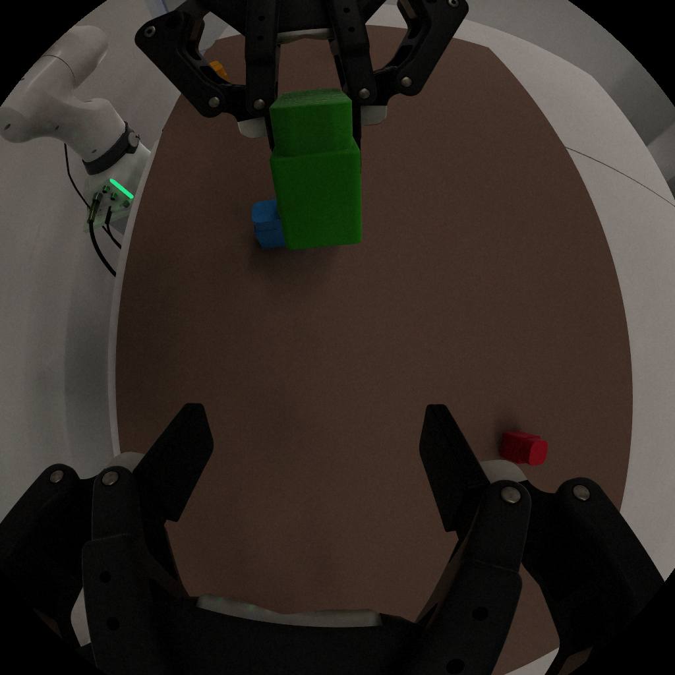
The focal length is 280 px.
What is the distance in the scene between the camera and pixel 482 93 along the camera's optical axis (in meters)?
0.37

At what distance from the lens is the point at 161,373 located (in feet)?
0.94

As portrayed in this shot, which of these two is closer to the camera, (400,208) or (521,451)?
(521,451)

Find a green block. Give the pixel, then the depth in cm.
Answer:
(312, 120), 6.7 cm

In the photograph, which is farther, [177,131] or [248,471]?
[177,131]

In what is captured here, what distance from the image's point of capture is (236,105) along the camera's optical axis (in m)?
0.09

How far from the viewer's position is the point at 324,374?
288 millimetres

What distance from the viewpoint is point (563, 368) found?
29.0 centimetres

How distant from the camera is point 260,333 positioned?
0.963 feet

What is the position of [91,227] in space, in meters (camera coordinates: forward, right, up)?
(0.401, -0.517, 0.231)

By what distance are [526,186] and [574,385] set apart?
0.31 m

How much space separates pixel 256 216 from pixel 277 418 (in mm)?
207

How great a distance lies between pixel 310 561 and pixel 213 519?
0.12 m

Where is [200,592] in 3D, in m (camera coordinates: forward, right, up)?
(0.240, -0.188, -0.351)

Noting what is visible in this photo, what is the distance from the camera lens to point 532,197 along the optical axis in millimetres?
329

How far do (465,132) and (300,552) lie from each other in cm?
64.6

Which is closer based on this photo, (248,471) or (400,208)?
(248,471)

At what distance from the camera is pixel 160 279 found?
0.992 feet
